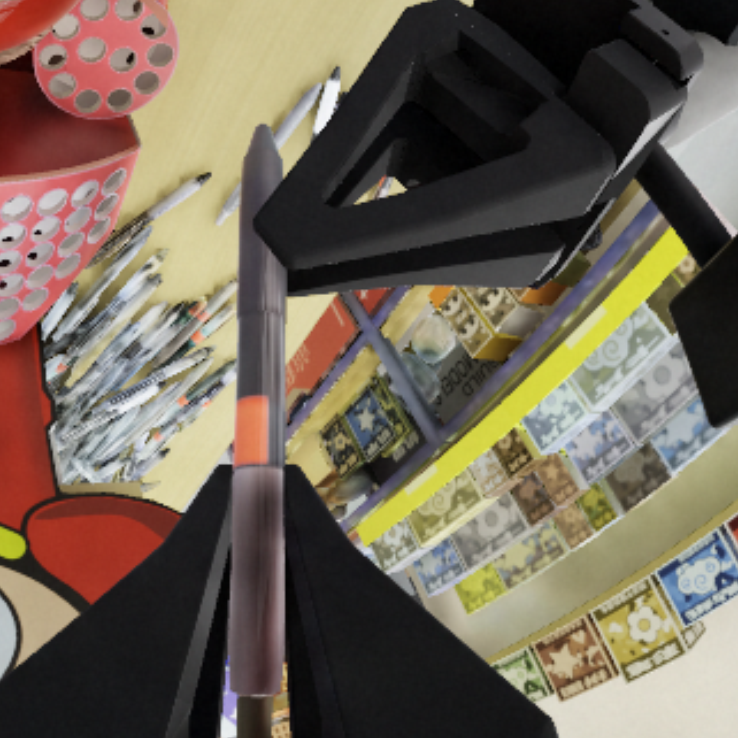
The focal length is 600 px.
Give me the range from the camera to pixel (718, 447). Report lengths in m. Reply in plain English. 1.34 m.
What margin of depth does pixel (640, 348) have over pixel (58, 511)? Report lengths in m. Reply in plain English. Something like 0.74 m.
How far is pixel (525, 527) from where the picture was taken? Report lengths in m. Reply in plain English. Its depth is about 1.21 m.
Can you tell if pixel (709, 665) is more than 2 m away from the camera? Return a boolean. false
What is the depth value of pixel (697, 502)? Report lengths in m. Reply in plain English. The depth is 1.37 m.
